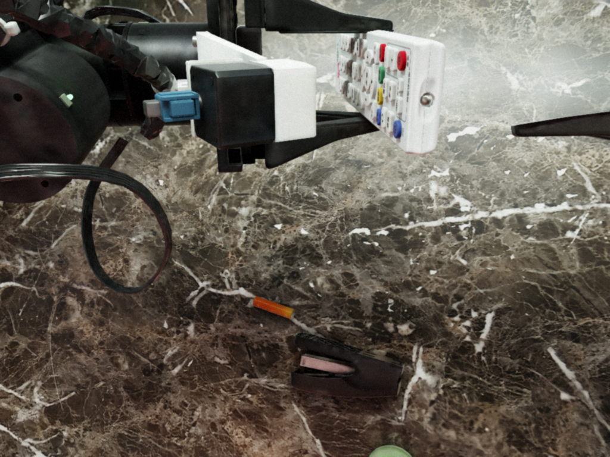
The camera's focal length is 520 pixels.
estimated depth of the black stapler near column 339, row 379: 466 mm
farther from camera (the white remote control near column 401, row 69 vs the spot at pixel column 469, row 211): the spot at pixel column 469, row 211
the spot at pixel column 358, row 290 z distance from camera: 501 mm
